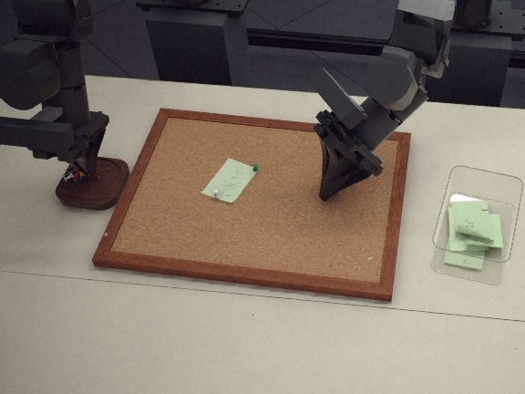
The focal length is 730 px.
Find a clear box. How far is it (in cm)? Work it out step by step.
Pixel: (469, 189)
Edge pixels: (438, 216), (514, 233)
Size in the image = √((514 − 438)² + (233 − 216)²) = 78 px
Real size ≈ 10.2 cm
Depth = focal length × real size ÷ size in the image = 730 × 10.2 ÷ 78 = 95.5 cm
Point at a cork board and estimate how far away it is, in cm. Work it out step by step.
Pixel: (141, 223)
Edge pixels: (126, 184), (401, 217)
Size in the image = √((401 − 126)² + (217 − 184)²) = 277 px
Real size ≈ 39.8 cm
Depth = focal length × real size ÷ size in the image = 730 × 39.8 ÷ 277 = 104.9 cm
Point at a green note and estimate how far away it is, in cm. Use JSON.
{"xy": [231, 189], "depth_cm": 105.3}
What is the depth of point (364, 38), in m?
2.35
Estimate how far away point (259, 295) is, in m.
0.95
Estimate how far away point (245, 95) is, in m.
1.21
